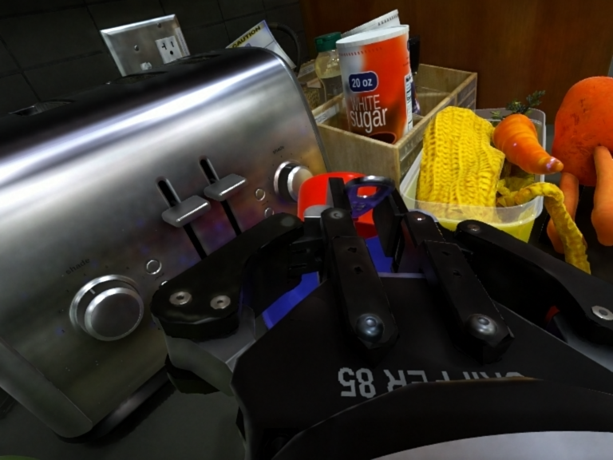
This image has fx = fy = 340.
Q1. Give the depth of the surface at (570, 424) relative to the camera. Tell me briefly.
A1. It's about 3.6 centimetres away.

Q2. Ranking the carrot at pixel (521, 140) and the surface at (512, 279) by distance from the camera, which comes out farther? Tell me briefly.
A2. The carrot at pixel (521, 140) is more distant.

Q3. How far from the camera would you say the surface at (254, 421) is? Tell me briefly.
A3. Its depth is about 6.2 centimetres.

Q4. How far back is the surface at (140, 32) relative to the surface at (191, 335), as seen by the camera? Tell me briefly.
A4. 36.1 centimetres more distance.

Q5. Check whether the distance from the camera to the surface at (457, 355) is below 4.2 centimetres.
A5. nope

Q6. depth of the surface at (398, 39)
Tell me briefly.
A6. About 33.7 centimetres.

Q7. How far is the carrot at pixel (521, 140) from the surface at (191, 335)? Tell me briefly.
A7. The distance is about 33.7 centimetres.

